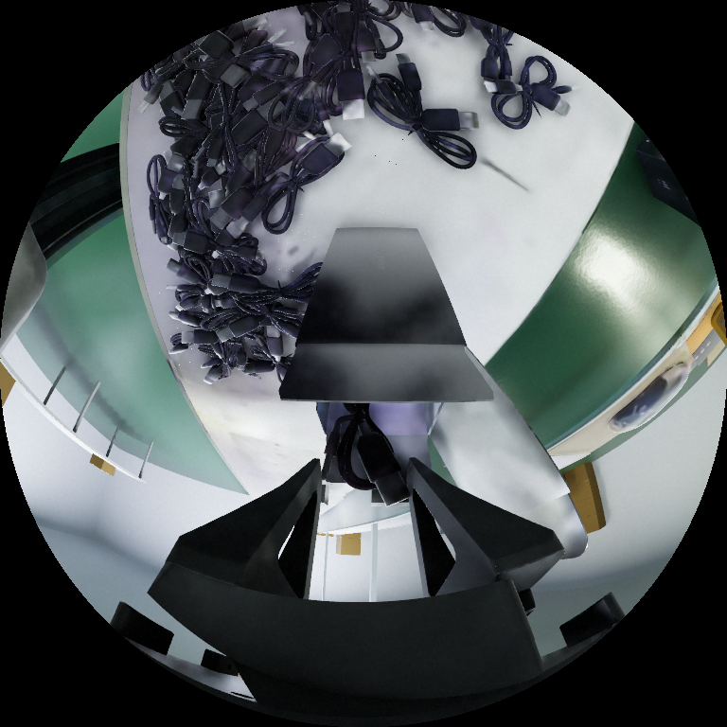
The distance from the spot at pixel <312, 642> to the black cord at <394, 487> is 8.4 cm.
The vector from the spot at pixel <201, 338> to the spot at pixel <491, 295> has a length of 27.2 cm.
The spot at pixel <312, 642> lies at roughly 2.1 cm from the camera.
